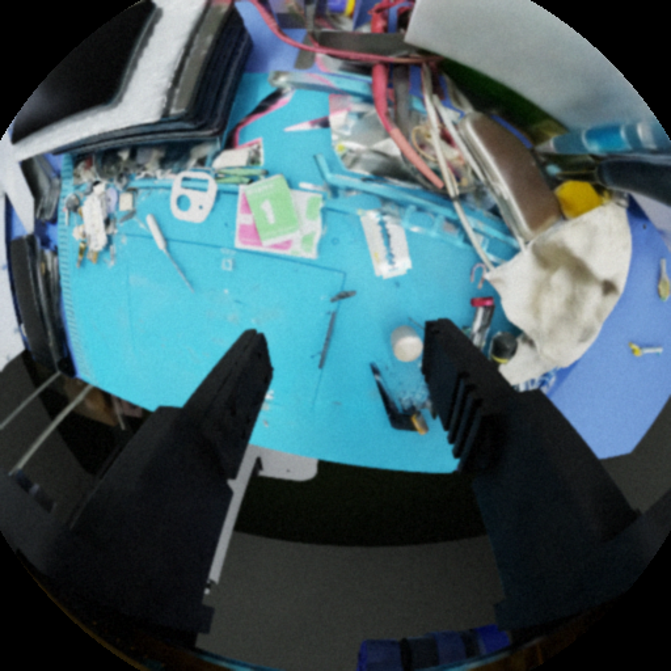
The hand-frame displacement from the fingertips to the small metallic scraps at (126, 155) is 5.8 inches to the left, 3.7 inches up and 3.4 inches forward.
Along the tool axis, the short cylinder sits beyond the tool tip by 3.0 inches.
Seen from the wrist camera, the short cylinder is offset from the fingertips by 1.4 inches to the right.
The lateral move that lines the hand up with the bronze phone at (532, 220) is 4.1 inches to the right.
